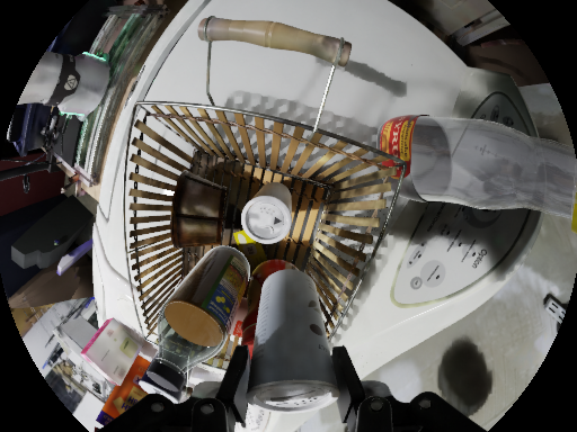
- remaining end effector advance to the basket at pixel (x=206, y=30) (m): 0.016
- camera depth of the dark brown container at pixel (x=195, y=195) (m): 0.184
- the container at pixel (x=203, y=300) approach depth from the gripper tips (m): 0.067
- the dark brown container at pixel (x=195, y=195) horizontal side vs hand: left
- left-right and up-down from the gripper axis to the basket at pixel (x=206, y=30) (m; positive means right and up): (-0.058, +0.203)
